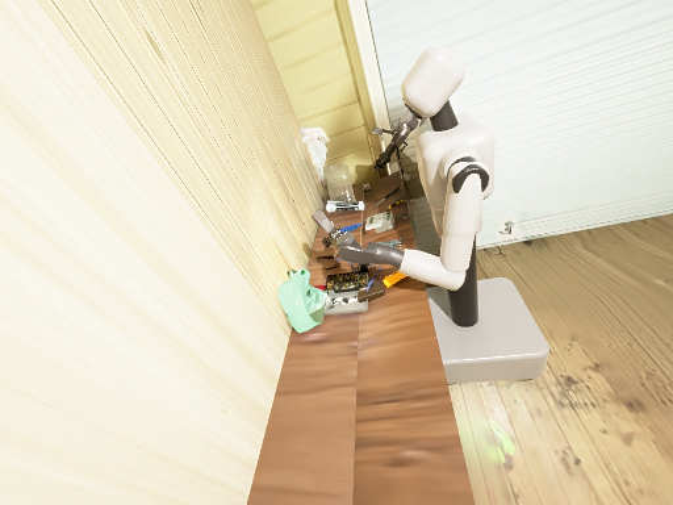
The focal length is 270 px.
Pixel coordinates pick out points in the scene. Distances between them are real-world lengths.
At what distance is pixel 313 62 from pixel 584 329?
203.6cm

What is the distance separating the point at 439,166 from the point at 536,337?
942 millimetres

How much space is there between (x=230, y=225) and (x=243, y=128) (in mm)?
452

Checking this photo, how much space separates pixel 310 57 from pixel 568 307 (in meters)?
1.999

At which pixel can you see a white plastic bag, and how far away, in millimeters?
[312, 144], 1693 millimeters

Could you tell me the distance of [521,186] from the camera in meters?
1.866

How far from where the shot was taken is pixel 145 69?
61.1 centimetres

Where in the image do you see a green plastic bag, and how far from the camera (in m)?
(309,305), 1.037 m

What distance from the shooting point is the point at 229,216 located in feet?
2.602

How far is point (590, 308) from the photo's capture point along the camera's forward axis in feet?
4.740

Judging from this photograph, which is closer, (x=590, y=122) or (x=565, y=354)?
(x=565, y=354)

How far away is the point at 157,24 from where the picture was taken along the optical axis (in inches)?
26.91

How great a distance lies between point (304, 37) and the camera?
57.26 inches

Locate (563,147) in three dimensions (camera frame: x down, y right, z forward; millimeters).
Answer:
(-658, 1429, 1692)

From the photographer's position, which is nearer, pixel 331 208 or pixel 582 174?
pixel 331 208

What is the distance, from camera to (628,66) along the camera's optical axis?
55.87 inches

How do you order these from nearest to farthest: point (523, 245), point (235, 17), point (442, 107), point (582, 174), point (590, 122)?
point (442, 107)
point (235, 17)
point (590, 122)
point (582, 174)
point (523, 245)

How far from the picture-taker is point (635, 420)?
106.7 cm

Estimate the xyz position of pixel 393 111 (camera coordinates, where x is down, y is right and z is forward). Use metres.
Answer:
(-0.869, 0.352, 1.651)
